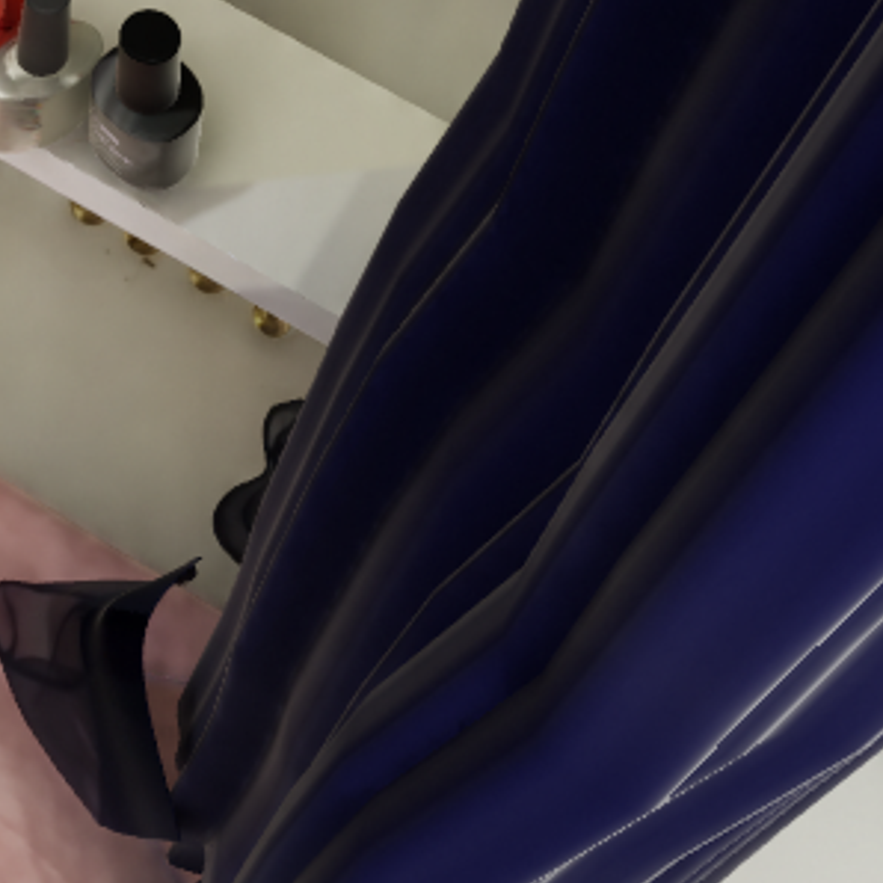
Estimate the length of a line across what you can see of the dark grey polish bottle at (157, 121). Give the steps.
Actual size ≈ 3.0 cm
Edge pixels: (89, 112), (200, 127)
Size in the image = √((200 − 89)² + (127 − 112)²) = 112 px
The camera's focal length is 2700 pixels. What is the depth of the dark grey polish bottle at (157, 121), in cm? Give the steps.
Distance = focal length × actual size / size in the image = 2700 × 3.0 / 112 = 72.3 cm
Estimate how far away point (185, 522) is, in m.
0.829
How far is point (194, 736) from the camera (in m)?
0.711
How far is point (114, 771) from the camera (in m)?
0.733
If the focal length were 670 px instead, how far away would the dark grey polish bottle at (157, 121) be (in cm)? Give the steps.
Distance = focal length × actual size / size in the image = 670 × 3.0 / 112 = 17.9 cm
